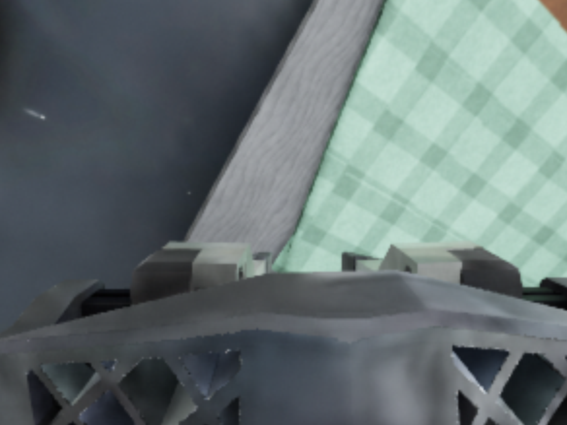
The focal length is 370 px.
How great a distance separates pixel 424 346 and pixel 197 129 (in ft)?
0.912

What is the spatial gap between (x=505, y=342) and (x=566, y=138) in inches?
9.93

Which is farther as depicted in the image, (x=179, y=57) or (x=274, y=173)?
(x=179, y=57)

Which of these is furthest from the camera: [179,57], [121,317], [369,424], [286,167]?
[179,57]

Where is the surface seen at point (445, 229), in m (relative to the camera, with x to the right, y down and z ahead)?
(0.119, 0.013, 0.269)

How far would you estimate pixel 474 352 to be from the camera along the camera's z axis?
0.066 metres

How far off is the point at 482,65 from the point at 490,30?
18 millimetres

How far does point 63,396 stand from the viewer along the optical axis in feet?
0.238

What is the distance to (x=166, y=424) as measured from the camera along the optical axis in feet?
0.214

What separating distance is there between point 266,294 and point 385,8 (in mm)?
193

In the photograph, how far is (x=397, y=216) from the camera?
0.258 metres

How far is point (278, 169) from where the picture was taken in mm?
238

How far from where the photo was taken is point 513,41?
216 mm

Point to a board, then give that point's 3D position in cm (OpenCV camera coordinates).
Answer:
(298, 98), at (0.9, -6.7, 22.0)

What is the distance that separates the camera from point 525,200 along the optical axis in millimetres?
265

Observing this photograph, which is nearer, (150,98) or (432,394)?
(432,394)

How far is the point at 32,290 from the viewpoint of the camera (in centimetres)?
34.9

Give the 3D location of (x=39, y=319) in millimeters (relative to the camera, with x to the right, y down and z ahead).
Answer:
(-58, 26, 88)
